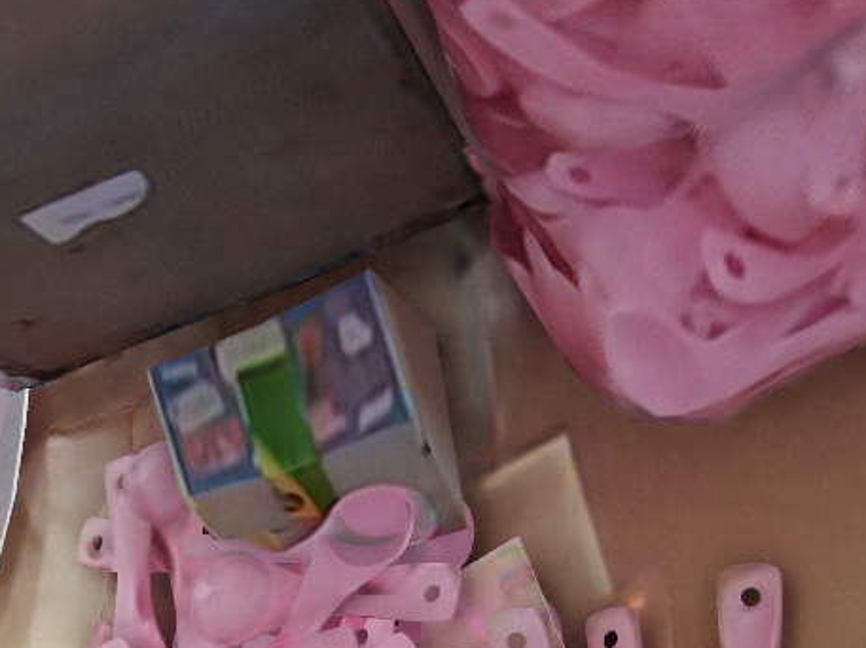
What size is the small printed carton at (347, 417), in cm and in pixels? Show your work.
True size ≈ 10.2 cm
Endpoints: (172, 466), (445, 391)
Size in the image = √((445 − 172)² + (466 − 391)²) = 283 px
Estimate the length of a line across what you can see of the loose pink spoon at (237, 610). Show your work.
True size ≈ 3.6 cm
Endpoints: (222, 647), (259, 559)
Size in the image = √((259 − 222)² + (647 − 559)²) = 95 px
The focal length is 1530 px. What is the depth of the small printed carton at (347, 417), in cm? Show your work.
Distance = focal length × true size / size in the image = 1530 × 10.2 / 283 = 55.1 cm
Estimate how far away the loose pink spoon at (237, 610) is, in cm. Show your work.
Distance = focal length × true size / size in the image = 1530 × 3.6 / 95 = 58.0 cm
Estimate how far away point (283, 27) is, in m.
0.410
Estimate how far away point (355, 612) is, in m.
0.539
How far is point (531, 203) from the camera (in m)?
0.471
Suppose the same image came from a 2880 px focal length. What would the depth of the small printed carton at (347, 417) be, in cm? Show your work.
Distance = focal length × true size / size in the image = 2880 × 10.2 / 283 = 103.8 cm
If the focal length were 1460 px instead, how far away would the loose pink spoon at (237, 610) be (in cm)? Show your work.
Distance = focal length × true size / size in the image = 1460 × 3.6 / 95 = 55.3 cm
